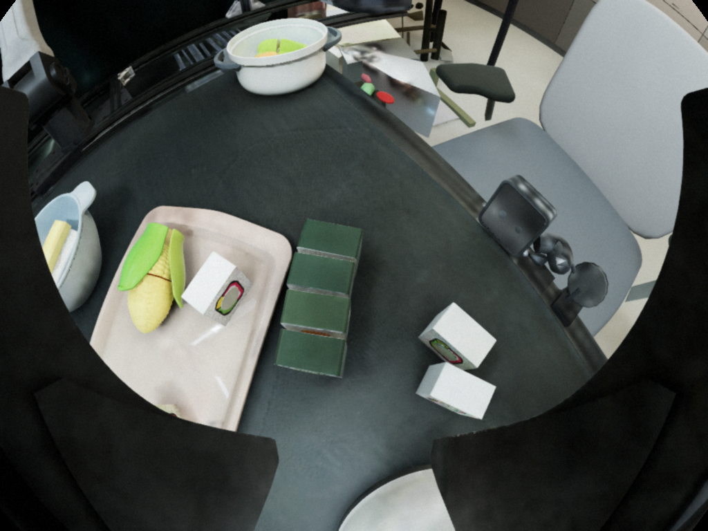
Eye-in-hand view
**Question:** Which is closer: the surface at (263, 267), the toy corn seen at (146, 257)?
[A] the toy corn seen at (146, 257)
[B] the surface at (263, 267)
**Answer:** [A]

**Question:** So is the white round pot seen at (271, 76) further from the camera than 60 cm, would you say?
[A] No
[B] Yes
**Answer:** [A]

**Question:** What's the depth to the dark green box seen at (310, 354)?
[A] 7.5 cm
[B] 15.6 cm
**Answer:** [B]

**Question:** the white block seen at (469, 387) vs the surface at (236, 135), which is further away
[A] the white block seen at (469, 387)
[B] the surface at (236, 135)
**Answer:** [B]

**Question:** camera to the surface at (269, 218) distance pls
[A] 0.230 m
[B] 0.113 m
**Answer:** [A]

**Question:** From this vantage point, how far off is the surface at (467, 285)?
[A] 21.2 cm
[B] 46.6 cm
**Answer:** [A]

